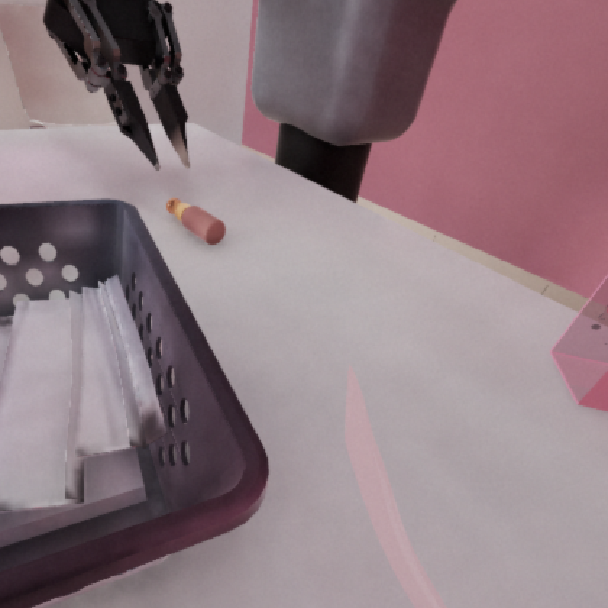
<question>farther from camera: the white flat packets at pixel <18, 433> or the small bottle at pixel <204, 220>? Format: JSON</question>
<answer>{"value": "small bottle"}</answer>
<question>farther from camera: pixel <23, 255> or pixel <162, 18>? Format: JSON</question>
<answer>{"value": "pixel <162, 18>"}</answer>
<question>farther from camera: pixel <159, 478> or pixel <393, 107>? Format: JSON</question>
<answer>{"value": "pixel <393, 107>"}</answer>
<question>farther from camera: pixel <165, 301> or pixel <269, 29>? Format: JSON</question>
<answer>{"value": "pixel <269, 29>"}</answer>
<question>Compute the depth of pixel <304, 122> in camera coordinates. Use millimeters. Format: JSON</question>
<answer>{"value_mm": 514}</answer>
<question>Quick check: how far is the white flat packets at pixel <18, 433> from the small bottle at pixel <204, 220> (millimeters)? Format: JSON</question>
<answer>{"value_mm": 202}</answer>
